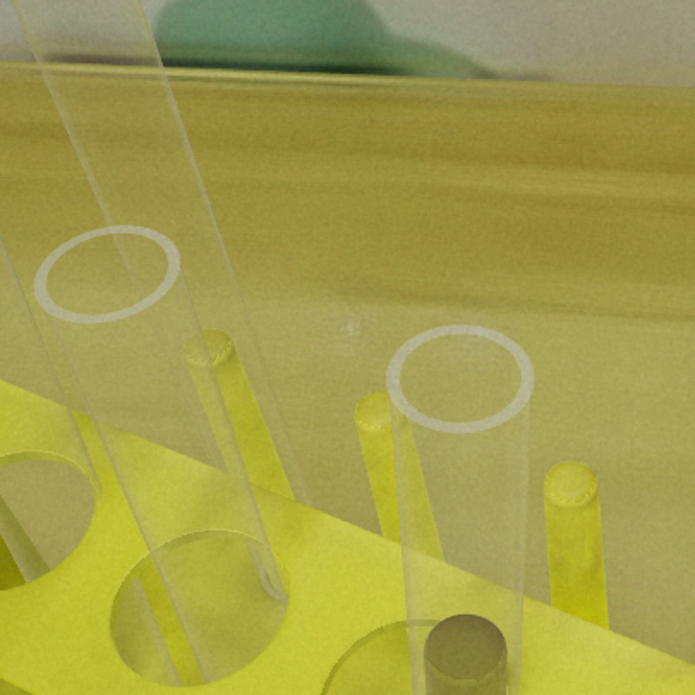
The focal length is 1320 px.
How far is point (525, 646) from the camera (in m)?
0.163
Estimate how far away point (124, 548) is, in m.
0.175
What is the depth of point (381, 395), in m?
0.199
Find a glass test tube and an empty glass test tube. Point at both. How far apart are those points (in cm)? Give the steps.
Glass test tube: at (467, 582), depth ≈ 13.2 cm
Empty glass test tube: at (201, 472), depth ≈ 14.6 cm
Gap in the image plane ≈ 3.2 cm
Depth gap = 14.6 - 13.2 = 1.4 cm
Total distance = √(gap in the image plane² + depth gap²) = √(3.2² + 1.4²) = 3.5 cm
